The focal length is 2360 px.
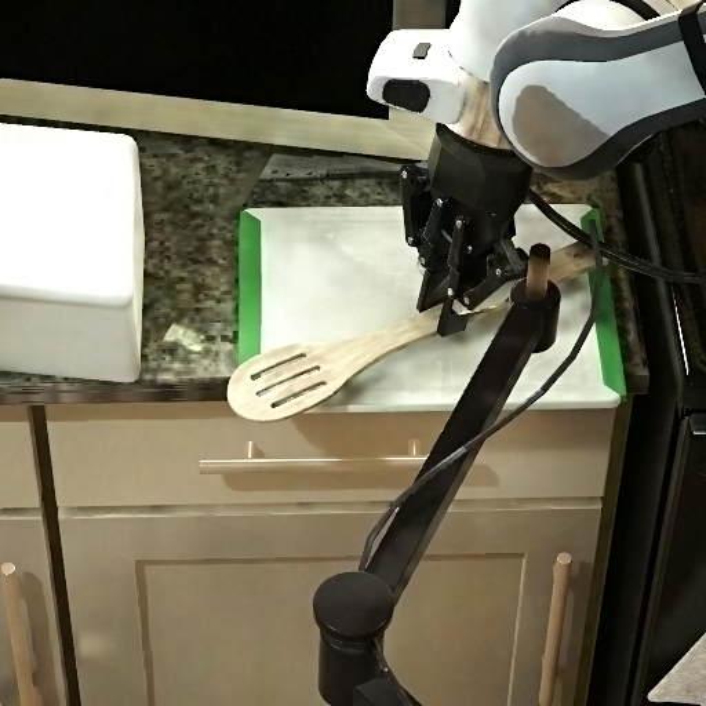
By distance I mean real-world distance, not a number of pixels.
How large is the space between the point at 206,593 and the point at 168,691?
14.3 cm

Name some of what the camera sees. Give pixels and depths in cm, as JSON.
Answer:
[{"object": "wooden slotted spatula", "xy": [342, 360], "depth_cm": 166.6}]

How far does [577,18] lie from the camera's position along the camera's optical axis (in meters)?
1.411

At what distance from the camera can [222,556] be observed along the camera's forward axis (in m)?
1.883

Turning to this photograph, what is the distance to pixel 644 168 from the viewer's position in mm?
1766

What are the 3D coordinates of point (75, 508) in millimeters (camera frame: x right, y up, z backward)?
(-217, -121, -1847)

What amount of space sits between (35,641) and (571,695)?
0.464m

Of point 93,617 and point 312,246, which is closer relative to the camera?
point 312,246

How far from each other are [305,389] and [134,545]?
289 millimetres

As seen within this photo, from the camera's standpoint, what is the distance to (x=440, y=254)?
1.669 m

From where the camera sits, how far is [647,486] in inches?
71.72

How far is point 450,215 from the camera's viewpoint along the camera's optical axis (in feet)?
5.375

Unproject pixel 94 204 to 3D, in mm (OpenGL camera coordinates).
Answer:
(-182, 105, -1667)

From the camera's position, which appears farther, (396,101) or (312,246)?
(312,246)

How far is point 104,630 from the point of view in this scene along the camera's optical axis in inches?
76.81

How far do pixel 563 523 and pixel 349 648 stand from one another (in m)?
0.682

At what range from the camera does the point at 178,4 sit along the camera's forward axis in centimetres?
175.7

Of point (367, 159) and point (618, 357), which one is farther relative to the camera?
point (367, 159)
